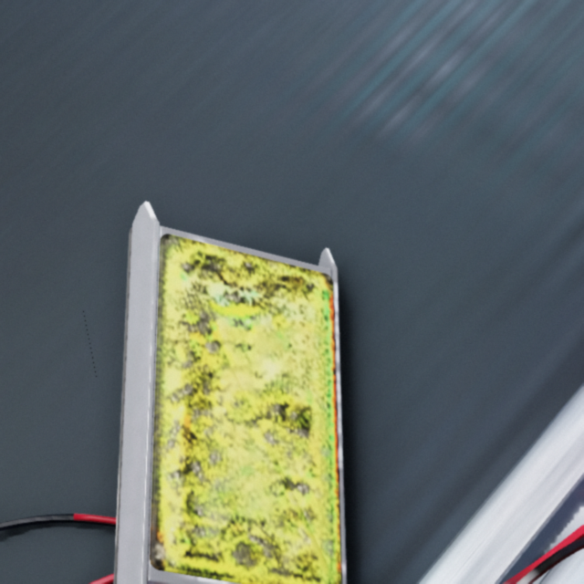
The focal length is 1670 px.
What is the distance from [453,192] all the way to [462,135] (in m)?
0.02

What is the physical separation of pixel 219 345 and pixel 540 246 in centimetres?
10.6

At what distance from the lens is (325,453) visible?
1.402ft

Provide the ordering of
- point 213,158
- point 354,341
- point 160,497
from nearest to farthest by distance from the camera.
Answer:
point 160,497, point 354,341, point 213,158

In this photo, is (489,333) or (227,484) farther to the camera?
(489,333)

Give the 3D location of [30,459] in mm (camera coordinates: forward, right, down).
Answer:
(448, -70, 45)

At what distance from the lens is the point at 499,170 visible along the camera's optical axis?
49.1 cm

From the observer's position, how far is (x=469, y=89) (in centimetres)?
50.6

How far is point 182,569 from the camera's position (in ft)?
1.29

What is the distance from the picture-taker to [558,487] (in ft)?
1.43

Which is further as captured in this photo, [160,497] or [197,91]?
[197,91]

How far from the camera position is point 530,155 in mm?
494

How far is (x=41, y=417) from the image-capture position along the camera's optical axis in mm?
454

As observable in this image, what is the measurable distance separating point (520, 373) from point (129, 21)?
16.9 centimetres

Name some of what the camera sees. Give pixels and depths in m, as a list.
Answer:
- yellow battery pack (243, 428): 0.419 m

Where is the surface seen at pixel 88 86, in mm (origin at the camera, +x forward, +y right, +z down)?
(510, -62, -63)

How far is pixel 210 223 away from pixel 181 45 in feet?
0.22

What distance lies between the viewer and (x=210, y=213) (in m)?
0.49
